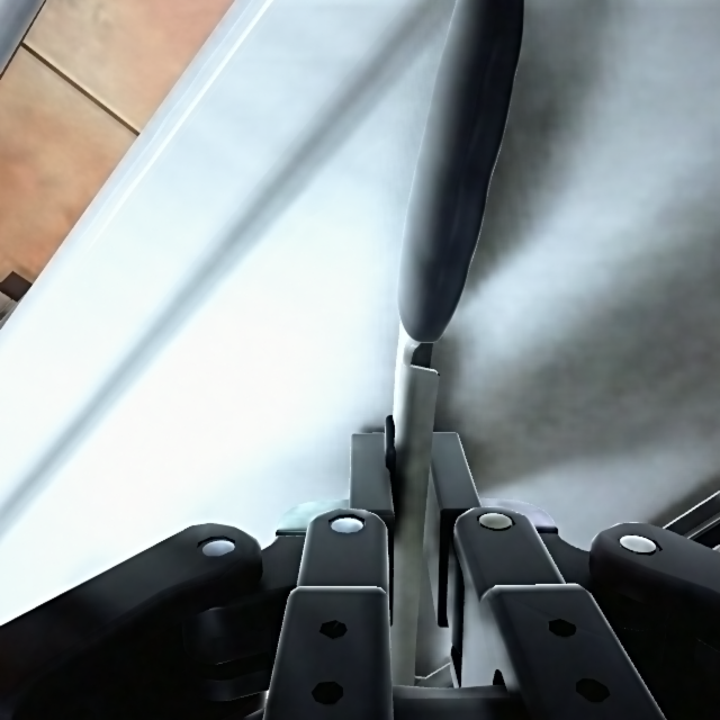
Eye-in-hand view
Quick one: depth of the spot at pixel column 109, row 622?
~8.1 centimeters.
Estimate the distance between the camera and the spot at pixel column 676, row 681.
~10.2 centimeters.
Is the spot at pixel column 375, row 18 nearer the camera than the spot at pixel column 525, row 429 is? (yes/no)
Yes.
